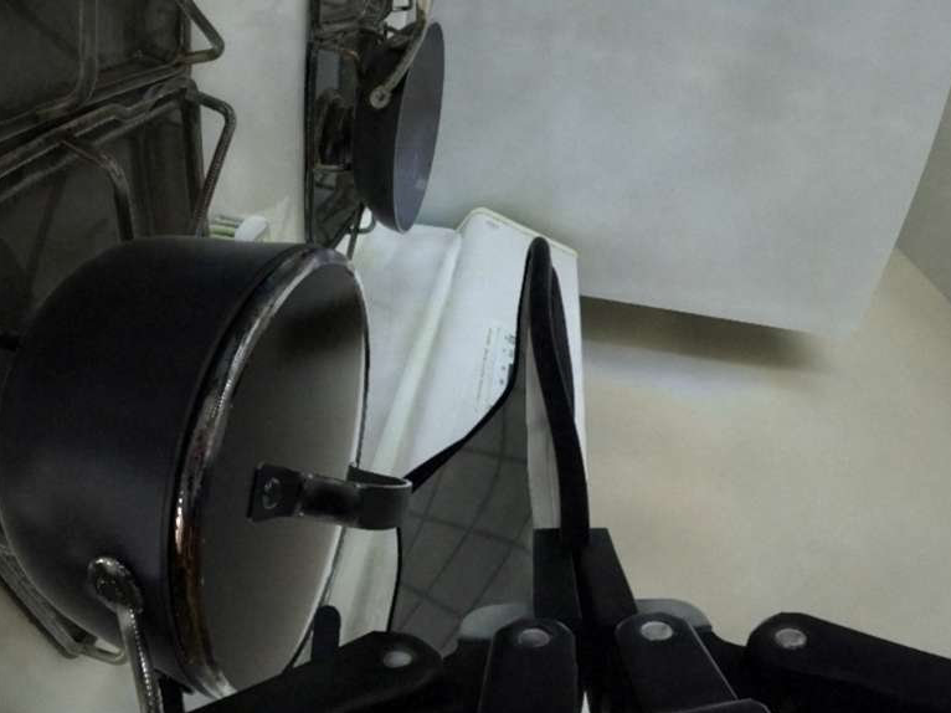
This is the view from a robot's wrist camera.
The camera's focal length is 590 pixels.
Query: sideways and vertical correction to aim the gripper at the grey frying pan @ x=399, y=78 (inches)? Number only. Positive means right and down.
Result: [-3.9, -8.4]
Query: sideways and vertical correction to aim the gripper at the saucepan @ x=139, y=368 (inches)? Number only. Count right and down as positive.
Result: [-4.2, -1.6]
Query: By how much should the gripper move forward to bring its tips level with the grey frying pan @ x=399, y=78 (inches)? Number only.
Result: 12.5
